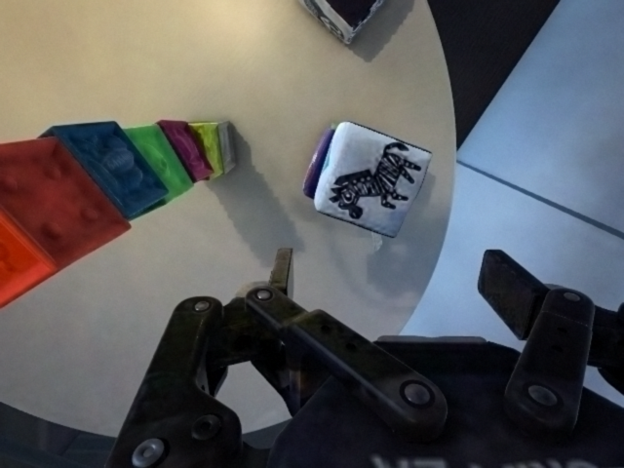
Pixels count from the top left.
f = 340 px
Q1. Which is closest to the camera between the grey cube at pixel (226, 167) and the spot at pixel (134, 376)? Reply in plain English.
A1. Looks like the grey cube at pixel (226, 167).

Q2. What depth does the camera see the zebra patterned cube at pixel (357, 161) at? Reply in plain English.
A2. Maybe 27.6 cm.

Q3. For this image, determine the depth of the spot at pixel (59, 259). Reply in plain English.
A3. I'd estimate 13.7 cm.

Q4. Which is the more faraway one, the blue cube at pixel (116, 165) or the yellow-green cube at pixel (208, 145)? Reply in plain English.
A4. The yellow-green cube is further.

Q5. Need to know the nearer one: the magenta cube at pixel (187, 140) or the spot at pixel (198, 365). Reply in plain English.
A5. It's the spot at pixel (198, 365).

Q6. Please tell me the depth of the spot at pixel (616, 362) as seen from the camera. Reply in plain English.
A6. Approximately 10.8 cm.

